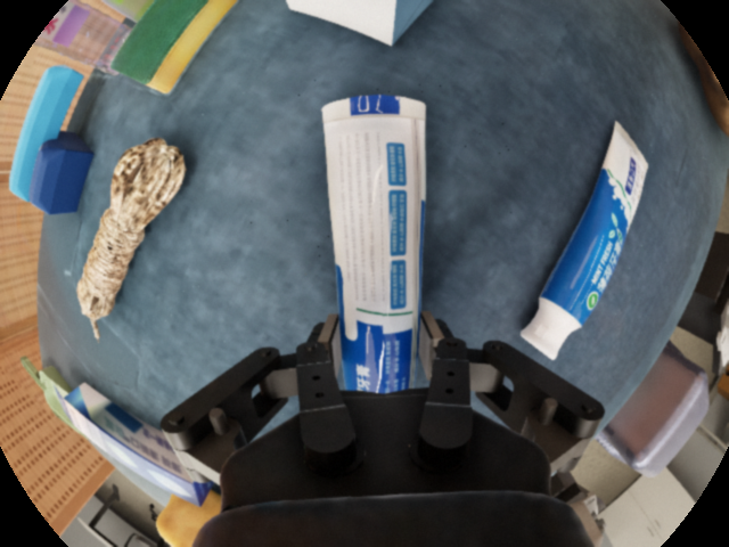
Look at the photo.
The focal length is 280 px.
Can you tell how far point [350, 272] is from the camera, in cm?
12.8 cm
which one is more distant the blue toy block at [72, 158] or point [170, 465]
point [170, 465]
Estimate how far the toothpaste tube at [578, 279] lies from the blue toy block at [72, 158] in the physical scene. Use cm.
40.9 cm
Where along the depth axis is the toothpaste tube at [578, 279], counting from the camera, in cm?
13.8 cm
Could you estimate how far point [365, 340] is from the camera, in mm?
127 mm
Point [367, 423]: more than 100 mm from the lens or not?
no
